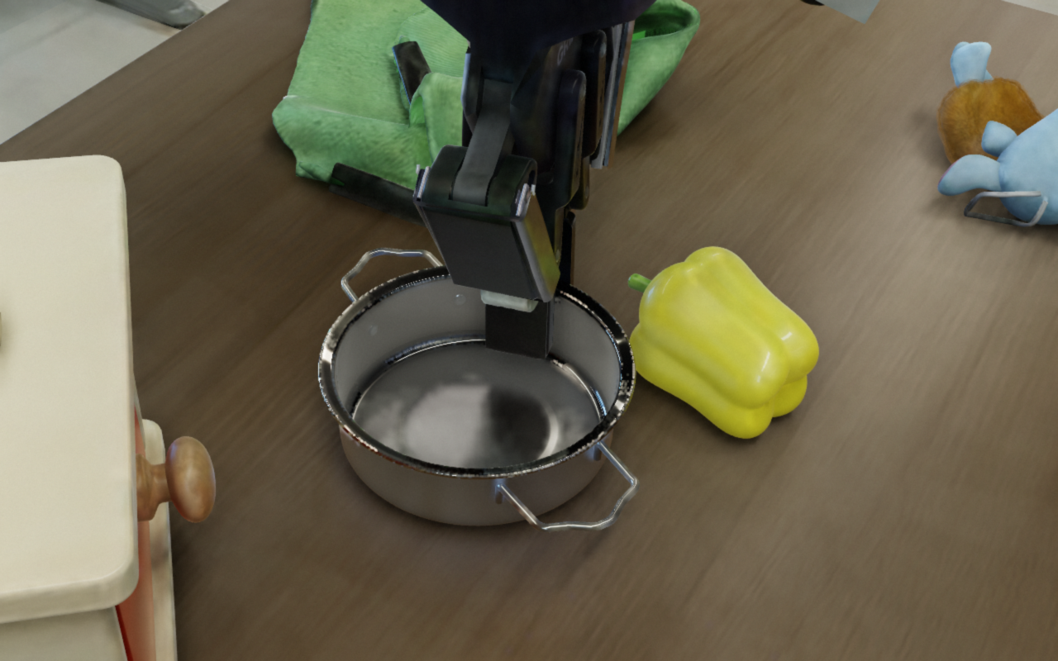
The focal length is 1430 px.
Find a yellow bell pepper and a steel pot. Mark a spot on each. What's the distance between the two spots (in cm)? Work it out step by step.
Yellow bell pepper: pixel (686, 311), depth ≈ 46.0 cm
Steel pot: pixel (550, 428), depth ≈ 47.2 cm
Offset in the image plane ≈ 5.8 cm
Depth offset = 47.2 − 46.0 = 1.2 cm
Straight-line distance = √(offset in the image plane² + depth offset²) = √(5.8² + 1.2²) = 5.9 cm
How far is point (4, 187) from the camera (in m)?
0.375
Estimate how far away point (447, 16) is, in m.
0.388
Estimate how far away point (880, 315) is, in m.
0.524
